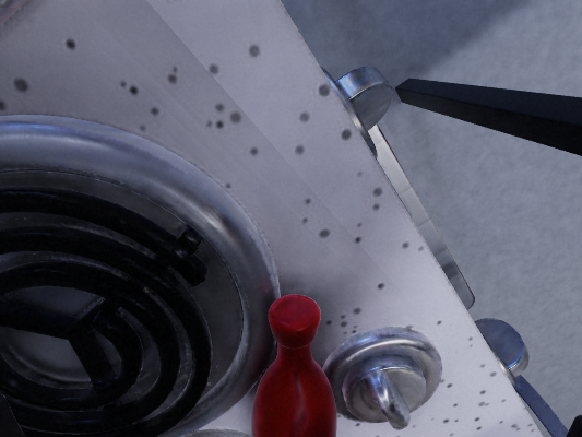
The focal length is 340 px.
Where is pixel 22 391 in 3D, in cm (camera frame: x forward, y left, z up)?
(11.6, 8.8, -5.7)

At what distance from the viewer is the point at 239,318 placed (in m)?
0.123

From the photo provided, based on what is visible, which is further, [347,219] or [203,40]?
[347,219]

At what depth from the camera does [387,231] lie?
0.393 ft

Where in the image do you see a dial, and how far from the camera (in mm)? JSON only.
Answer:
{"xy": [365, 385], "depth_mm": 133}

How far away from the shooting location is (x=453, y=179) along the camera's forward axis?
30.21 inches

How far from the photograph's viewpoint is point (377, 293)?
0.430 feet

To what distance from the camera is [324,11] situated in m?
0.614

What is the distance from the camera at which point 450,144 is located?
28.82 inches

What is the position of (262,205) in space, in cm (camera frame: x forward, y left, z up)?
(11.3, 0.9, 0.4)

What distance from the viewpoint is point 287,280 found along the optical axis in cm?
12.6

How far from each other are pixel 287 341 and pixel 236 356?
0.036 metres

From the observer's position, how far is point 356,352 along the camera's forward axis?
135 millimetres

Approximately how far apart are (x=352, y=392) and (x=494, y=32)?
2.503 feet

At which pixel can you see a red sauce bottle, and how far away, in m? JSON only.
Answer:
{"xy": [312, 408], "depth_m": 0.114}

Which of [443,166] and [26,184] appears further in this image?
[443,166]

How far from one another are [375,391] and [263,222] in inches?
3.10

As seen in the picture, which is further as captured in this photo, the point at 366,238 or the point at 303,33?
the point at 303,33
